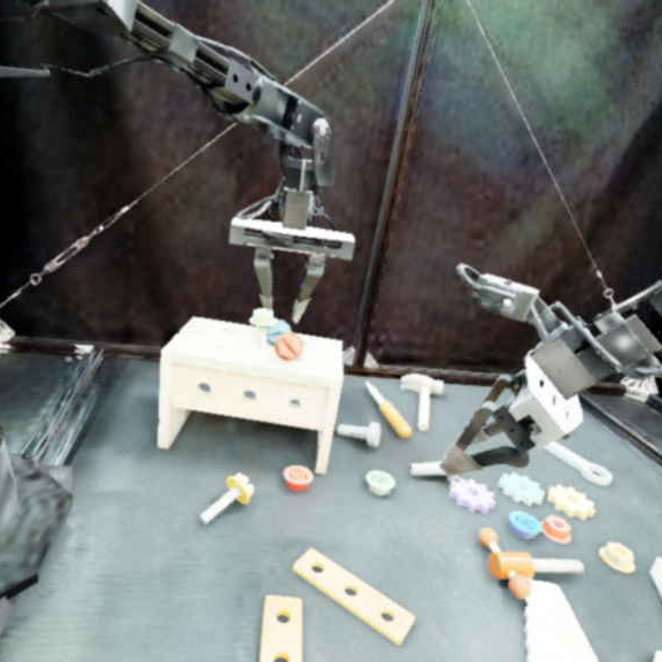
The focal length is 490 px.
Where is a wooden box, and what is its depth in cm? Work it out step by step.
Pixel: (214, 355)
Endpoints: (159, 379), (337, 408)
Apparent span = sqrt((337 - 159)^2 + (408 - 379)^2) = 180 px
Real span: about 20.5 cm
Distance = focal length * real span / apparent span = 490 * 20.5 / 180 = 55.8 cm
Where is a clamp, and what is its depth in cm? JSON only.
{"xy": [506, 566], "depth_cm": 46.4}
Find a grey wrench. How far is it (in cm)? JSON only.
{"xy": [570, 459], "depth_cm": 69.7}
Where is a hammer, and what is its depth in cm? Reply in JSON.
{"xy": [412, 382], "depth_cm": 84.6}
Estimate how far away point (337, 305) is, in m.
0.843
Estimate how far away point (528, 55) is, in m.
0.748
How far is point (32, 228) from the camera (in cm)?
72.2
